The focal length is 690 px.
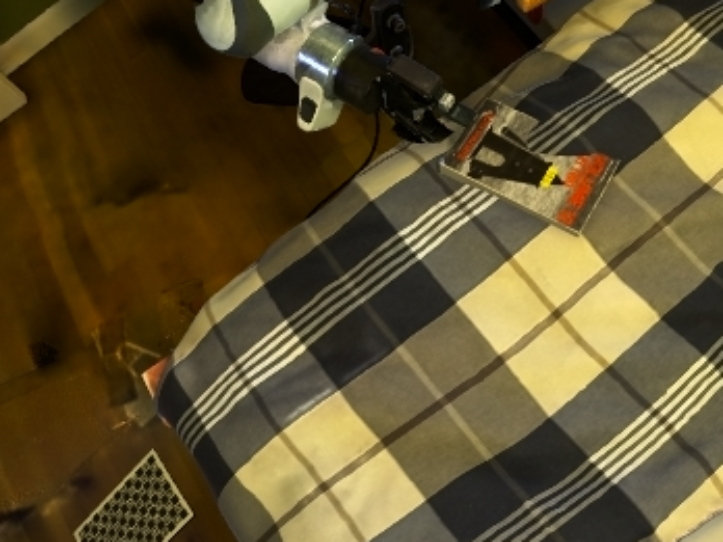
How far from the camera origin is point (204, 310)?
791 mm

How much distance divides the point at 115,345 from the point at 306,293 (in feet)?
3.084

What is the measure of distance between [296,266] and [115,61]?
1.309 m

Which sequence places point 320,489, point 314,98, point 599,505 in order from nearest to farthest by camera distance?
point 599,505 < point 320,489 < point 314,98

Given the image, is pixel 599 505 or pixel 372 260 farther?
pixel 372 260

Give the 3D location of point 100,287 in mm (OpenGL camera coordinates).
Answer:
(-623, -46, -1564)

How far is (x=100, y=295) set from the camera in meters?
1.557

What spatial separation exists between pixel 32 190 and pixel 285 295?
1.277 m

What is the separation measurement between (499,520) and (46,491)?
1.229m

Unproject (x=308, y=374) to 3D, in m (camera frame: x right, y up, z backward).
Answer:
(-0.056, -0.108, -0.708)

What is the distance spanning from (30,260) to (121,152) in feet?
1.209

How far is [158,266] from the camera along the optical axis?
5.062ft

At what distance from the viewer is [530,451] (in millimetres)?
643

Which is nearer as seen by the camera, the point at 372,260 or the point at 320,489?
the point at 320,489

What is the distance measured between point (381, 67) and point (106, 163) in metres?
1.132

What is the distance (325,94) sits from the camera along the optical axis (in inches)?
31.49

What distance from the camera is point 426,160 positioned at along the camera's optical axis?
775 mm

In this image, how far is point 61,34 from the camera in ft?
6.097

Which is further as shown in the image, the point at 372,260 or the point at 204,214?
the point at 204,214

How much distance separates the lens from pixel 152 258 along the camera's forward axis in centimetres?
155.3

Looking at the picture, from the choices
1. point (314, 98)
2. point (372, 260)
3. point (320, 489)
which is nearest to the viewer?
point (320, 489)

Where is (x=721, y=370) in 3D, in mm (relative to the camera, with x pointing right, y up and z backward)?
(364, -107, -628)

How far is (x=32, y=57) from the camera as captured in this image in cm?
186.0
